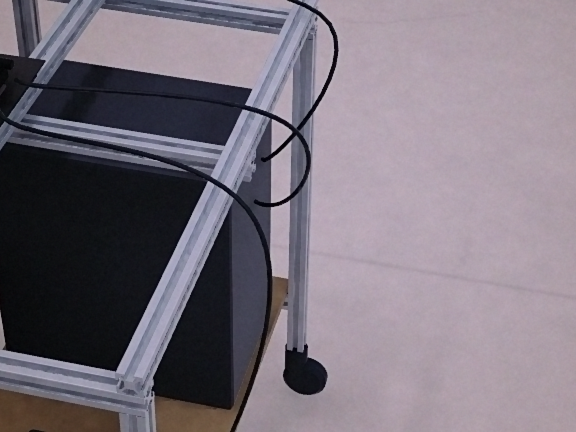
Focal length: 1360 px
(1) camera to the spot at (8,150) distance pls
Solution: ~1.27 m
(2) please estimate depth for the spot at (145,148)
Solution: ~1.17 m
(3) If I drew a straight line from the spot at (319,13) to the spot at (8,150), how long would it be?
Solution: ~0.32 m
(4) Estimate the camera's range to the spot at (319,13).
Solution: ~1.28 m
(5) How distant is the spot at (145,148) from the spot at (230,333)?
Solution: ~0.26 m
